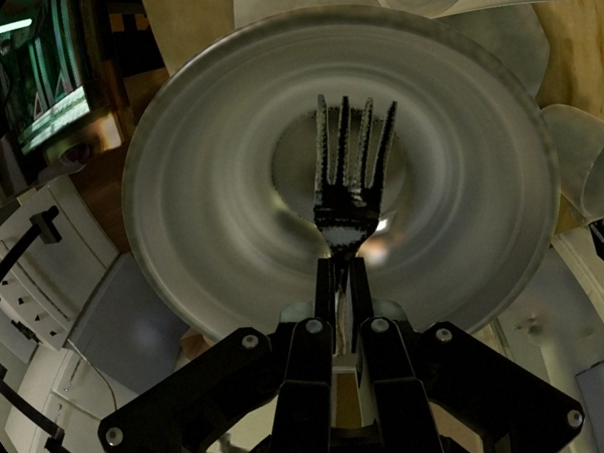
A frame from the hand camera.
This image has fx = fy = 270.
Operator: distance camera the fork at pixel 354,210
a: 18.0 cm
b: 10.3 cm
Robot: b: 10.3 cm
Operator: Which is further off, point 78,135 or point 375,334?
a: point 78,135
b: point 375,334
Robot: a: point 78,135
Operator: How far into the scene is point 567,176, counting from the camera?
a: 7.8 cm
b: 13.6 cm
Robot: b: 13.6 cm
